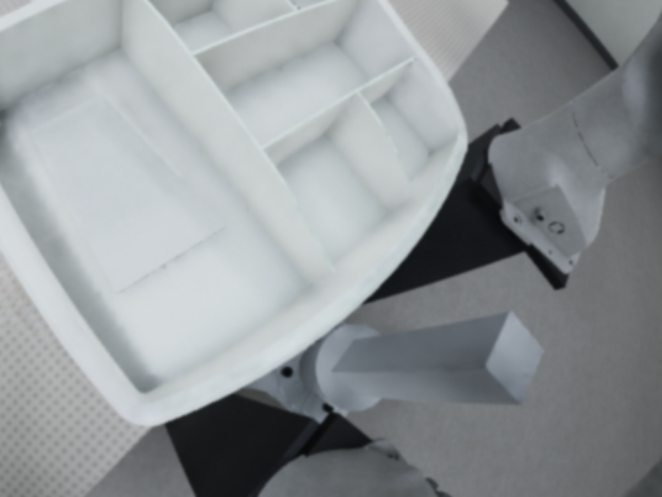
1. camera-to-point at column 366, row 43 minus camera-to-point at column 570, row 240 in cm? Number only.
-30.2
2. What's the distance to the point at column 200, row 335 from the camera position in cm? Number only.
15.7
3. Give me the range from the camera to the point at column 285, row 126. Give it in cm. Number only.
20.0
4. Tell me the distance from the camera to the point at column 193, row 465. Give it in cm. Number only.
48.9
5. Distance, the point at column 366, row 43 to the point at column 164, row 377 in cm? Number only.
19.8
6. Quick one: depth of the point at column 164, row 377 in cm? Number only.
14.7
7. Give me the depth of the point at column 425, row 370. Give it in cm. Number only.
51.6
